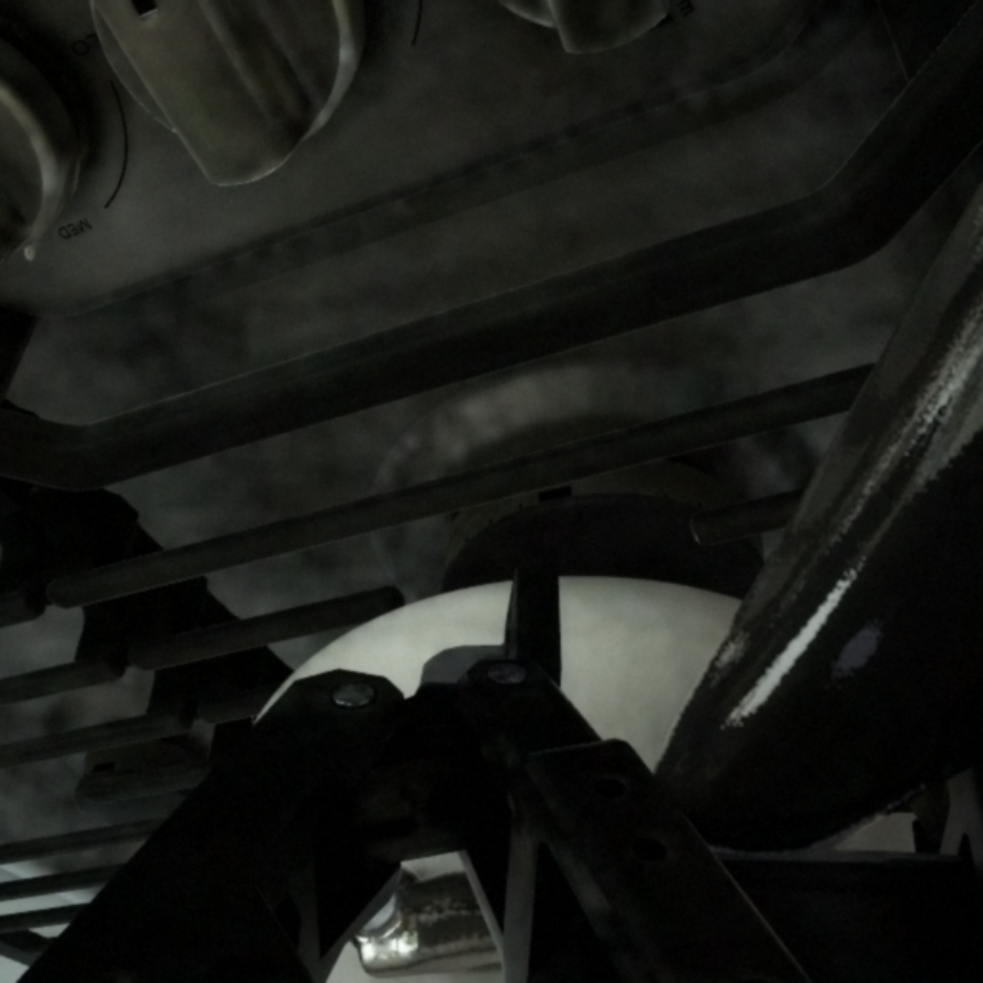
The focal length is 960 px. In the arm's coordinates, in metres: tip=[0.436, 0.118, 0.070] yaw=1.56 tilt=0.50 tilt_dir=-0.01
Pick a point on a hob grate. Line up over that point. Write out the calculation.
Hob grate: pixel (959, 86)
Where the gripper would land: (636, 231)
Error right in the image ≈ 0.038 m
Error up in the image ≈ 0.070 m
Image right, in the arm's axes = (cos(yaw), sin(yaw)) = (cos(1.56), sin(1.56)) = (0.011, 1.000)
Image up, in the arm's axes = (-sin(yaw), cos(yaw)) = (-1.000, 0.011)
Move = error right × image right + error up × image up = 0.038 × (0.011, 1.000) + 0.070 × (-1.000, 0.011) = (-0.070, 0.039) m
Target = tip + move = (0.436, 0.118) + (-0.070, 0.039) = (0.366, 0.157) m
Distance to move = √((-0.070)² + 0.039²) = 0.080 m
Lined up to begin with (within 0.02 m)? 0.080 ≥ 0.02, so no
